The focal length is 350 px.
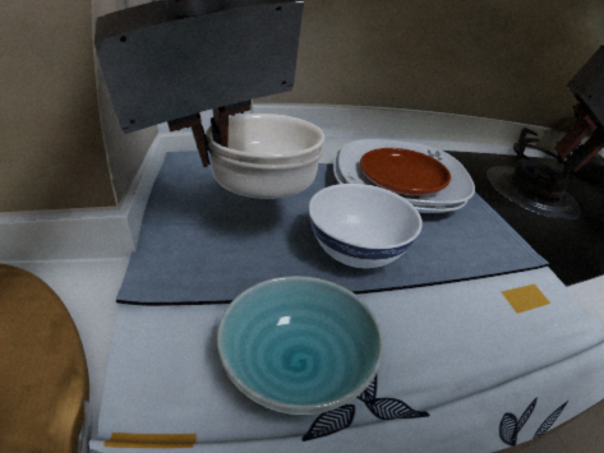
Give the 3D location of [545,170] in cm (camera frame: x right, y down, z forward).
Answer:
(47.6, -10.9, 56.5)

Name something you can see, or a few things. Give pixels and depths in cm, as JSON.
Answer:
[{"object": "white bowl", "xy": [340, 222], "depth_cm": 40.7}, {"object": "cream bowl", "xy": [287, 134], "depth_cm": 39.0}, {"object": "reddish-brown round dish", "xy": [385, 166], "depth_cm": 52.9}, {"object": "teal swirl bowl", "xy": [327, 343], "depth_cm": 27.6}, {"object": "stove burner", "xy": [559, 181], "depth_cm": 52.3}]

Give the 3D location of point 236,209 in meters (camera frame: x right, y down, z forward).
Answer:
(-0.084, -0.021, 0.447)

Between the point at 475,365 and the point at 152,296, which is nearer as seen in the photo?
the point at 475,365

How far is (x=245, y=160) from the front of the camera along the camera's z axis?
29.7cm

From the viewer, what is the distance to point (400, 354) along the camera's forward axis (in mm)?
282

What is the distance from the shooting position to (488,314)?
0.320 m

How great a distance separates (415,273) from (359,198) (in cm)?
11.1

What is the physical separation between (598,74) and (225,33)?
41.6 centimetres

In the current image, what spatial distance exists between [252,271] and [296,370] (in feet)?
0.419

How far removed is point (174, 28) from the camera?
190 millimetres

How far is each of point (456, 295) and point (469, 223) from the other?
15.7 centimetres

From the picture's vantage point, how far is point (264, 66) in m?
0.248

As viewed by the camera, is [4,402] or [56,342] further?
[56,342]

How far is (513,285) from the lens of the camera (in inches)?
14.03

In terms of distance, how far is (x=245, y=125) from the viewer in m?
0.381

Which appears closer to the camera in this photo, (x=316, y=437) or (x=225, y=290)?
(x=316, y=437)

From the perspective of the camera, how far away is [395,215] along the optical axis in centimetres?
39.4
